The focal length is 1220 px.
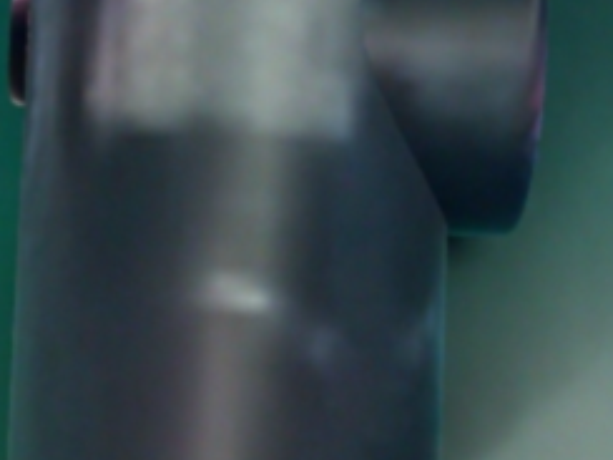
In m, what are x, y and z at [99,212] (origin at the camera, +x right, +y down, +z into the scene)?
(-0.020, -0.002, 0.117)

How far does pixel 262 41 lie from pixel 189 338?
0.094 ft

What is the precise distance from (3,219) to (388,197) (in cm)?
6.9

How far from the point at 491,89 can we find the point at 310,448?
3.9 cm

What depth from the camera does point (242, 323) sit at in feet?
0.371

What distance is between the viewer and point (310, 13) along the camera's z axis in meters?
0.118

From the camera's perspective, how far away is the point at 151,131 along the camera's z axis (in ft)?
0.380

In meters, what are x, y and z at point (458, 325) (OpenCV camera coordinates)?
(0.020, 0.012, 0.156)

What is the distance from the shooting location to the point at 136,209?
0.379 ft

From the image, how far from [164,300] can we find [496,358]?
0.057 meters

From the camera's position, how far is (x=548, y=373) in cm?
15.4

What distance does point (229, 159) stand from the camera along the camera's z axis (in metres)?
0.115

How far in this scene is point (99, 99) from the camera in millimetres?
119

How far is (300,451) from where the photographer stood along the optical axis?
0.113m

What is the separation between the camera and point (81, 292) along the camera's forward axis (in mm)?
117

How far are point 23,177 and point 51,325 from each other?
0.061 ft

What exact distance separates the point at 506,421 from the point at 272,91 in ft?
0.198

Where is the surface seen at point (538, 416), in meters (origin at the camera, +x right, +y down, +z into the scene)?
(0.029, 0.023, 0.153)
